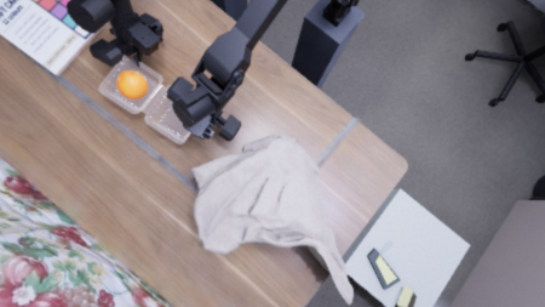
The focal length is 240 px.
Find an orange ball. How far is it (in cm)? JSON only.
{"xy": [125, 81], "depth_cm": 61.5}
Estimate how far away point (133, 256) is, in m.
0.644
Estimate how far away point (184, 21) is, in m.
0.727
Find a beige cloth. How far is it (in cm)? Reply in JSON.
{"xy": [230, 211], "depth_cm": 51.9}
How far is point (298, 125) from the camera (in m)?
0.710
